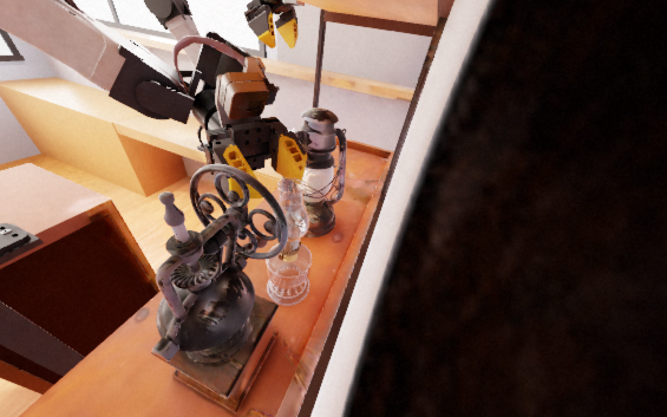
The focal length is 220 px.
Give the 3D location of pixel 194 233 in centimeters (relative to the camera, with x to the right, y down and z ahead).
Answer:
(-10.7, 1.9, 16.8)

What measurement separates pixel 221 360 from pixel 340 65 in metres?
1.942

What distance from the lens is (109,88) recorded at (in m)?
0.245

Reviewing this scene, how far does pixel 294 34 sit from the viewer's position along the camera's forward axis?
61.2cm

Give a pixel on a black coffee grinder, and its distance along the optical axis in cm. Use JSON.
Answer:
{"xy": [211, 344], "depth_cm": 18.4}

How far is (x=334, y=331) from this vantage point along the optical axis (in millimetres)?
328

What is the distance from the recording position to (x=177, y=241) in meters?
0.156

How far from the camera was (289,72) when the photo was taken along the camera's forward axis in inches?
63.37

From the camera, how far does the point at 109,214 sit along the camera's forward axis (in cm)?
92.4

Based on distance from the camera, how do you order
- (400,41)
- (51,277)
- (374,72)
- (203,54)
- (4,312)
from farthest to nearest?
(374,72) → (400,41) → (51,277) → (4,312) → (203,54)

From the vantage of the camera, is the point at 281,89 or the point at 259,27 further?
the point at 281,89

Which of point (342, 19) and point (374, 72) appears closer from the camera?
point (342, 19)

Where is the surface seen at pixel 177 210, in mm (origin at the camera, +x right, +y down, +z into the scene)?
(-102, 1, 143)

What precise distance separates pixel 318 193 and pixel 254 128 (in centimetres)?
17.6

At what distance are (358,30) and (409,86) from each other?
0.523 metres

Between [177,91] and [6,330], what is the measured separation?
544mm

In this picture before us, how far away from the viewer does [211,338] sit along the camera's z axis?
18.4cm

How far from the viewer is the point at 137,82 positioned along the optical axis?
9.92 inches
